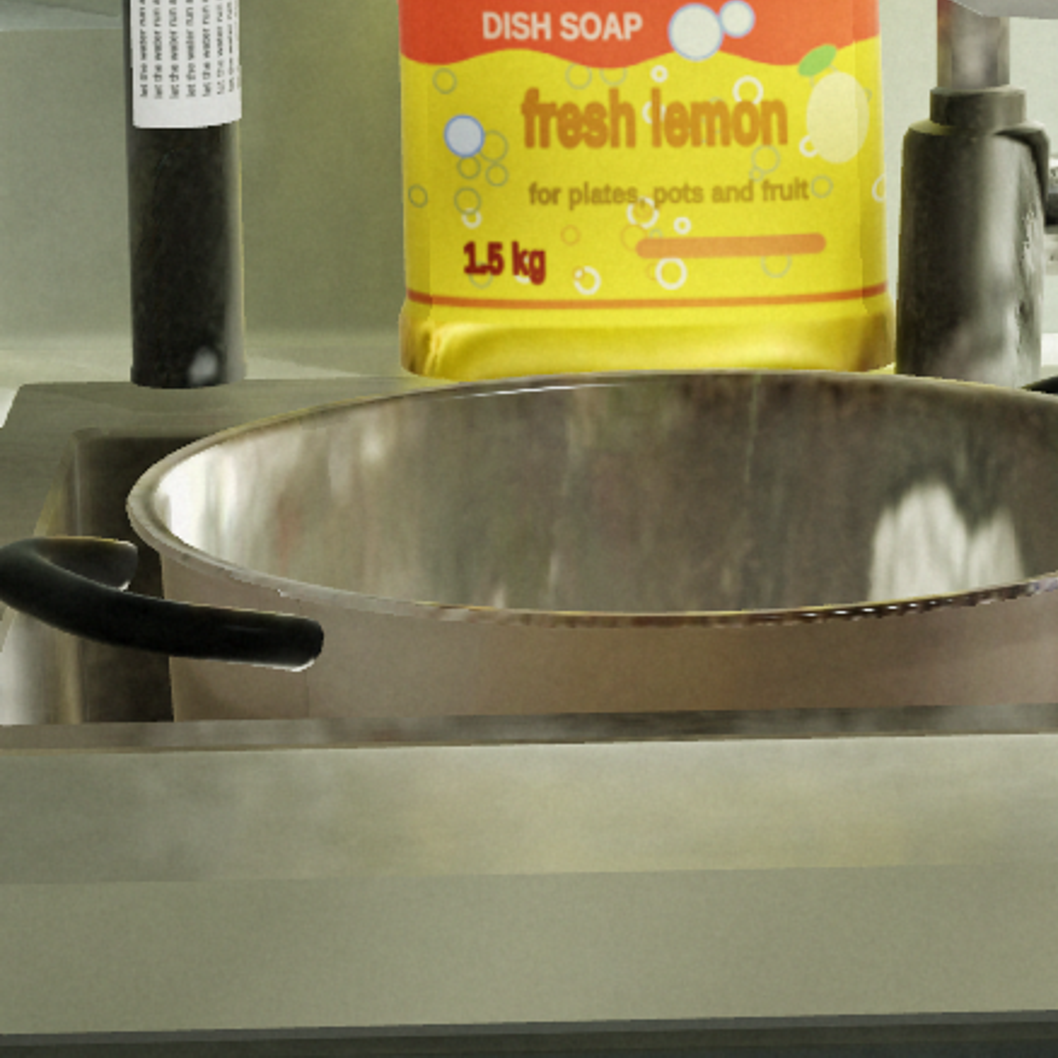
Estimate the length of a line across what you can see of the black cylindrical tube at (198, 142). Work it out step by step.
Real size ≈ 3.4 cm
Edge pixels: (126, 144), (239, 141)
Apparent size = √((239 - 126)² + (144 - 141)²) = 113 px
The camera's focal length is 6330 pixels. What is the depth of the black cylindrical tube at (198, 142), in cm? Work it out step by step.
Distance = focal length × real size / apparent size = 6330 × 3.4 / 113 = 190.5 cm
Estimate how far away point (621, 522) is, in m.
1.85
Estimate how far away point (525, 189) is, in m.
1.93
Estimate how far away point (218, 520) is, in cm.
175.6
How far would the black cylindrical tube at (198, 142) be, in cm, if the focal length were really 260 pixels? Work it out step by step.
Distance = focal length × real size / apparent size = 260 × 3.4 / 113 = 7.8 cm
